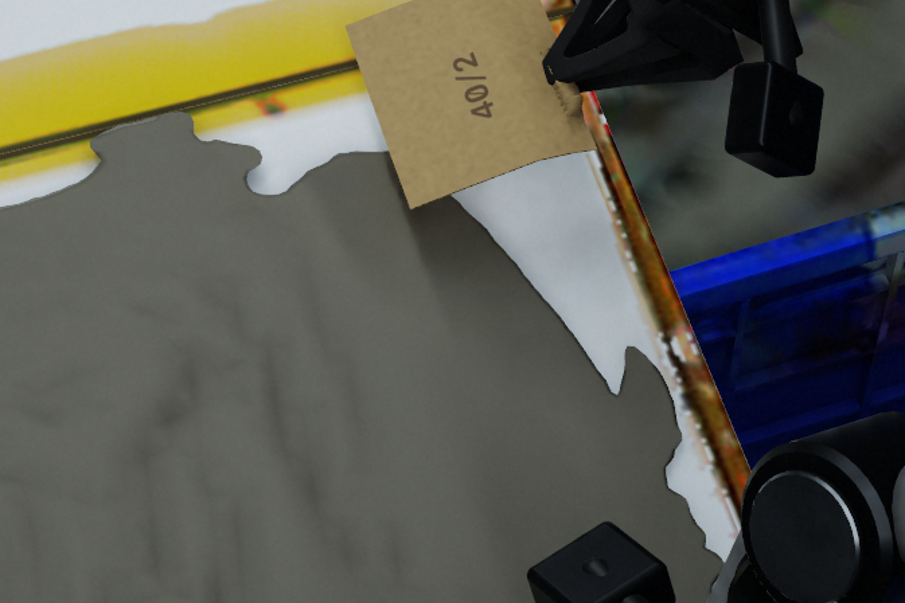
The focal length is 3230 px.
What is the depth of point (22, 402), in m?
1.473
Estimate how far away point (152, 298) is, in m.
1.507
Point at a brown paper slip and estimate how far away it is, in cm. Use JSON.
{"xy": [429, 63], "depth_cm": 153.0}
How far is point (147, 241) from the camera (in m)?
1.545
